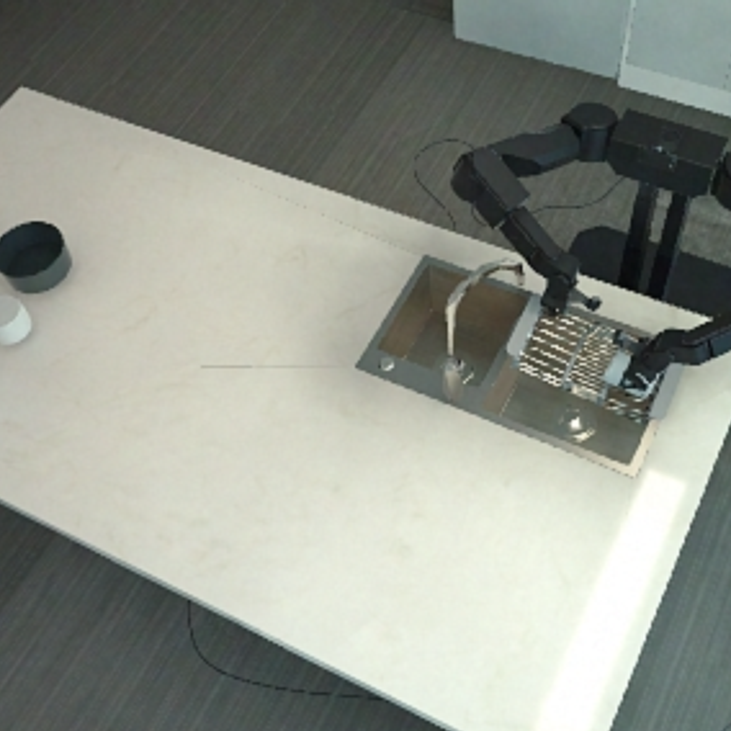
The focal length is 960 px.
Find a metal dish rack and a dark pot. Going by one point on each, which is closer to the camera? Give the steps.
Metal dish rack: at (665, 395), depth ≈ 233.1 cm
Dark pot: at (34, 263), depth ≈ 271.7 cm
Compare the depths: 233.1 < 271.7
Closer: metal dish rack
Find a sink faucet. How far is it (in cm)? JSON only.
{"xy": [451, 392], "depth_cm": 234.2}
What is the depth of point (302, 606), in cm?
214.8
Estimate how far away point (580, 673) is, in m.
2.02
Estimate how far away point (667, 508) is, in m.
2.19
